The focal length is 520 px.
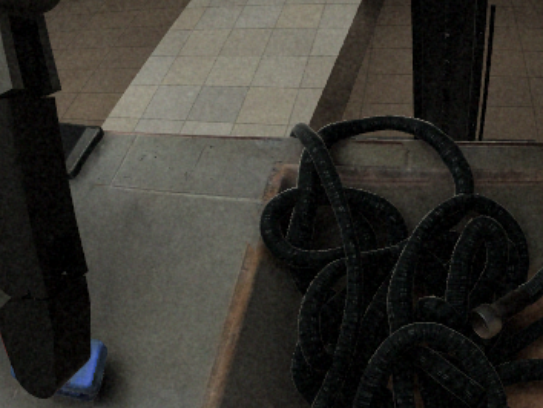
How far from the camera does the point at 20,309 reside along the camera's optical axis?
22.1 centimetres

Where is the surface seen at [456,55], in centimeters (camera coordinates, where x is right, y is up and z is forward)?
(36.4, 28.6, 94.3)

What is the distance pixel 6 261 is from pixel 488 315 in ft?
1.239

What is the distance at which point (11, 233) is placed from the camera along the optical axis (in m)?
0.212

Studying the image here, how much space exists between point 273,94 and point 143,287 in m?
1.534

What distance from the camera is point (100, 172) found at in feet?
2.085

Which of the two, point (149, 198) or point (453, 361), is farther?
point (149, 198)

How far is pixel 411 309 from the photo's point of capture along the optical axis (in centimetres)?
45.5

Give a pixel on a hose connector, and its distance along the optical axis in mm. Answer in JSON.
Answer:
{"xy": [483, 313], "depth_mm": 425}

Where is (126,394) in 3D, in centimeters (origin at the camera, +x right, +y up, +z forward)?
(-13.4, -17.9, 44.9)

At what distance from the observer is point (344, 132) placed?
0.583 m

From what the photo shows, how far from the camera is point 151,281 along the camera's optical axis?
0.522 meters

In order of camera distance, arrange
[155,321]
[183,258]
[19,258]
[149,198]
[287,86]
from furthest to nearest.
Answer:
[287,86] > [149,198] > [183,258] > [155,321] > [19,258]

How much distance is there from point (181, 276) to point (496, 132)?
5.244ft

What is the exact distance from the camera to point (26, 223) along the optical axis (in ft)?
0.688

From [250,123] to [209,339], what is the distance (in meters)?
1.474

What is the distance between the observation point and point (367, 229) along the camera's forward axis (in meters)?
0.545
